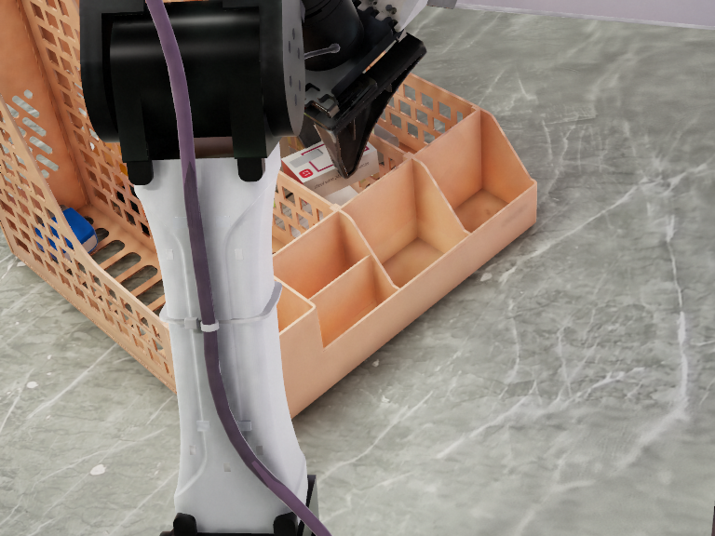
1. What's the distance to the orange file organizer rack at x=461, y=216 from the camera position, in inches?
38.4 inches.
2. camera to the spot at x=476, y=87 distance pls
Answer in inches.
43.7 inches.
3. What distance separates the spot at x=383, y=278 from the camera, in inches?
34.4 inches.
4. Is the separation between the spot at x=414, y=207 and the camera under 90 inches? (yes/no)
Yes.
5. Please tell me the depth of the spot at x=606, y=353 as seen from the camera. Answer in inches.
33.8 inches.
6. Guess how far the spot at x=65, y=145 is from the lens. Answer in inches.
38.7 inches.
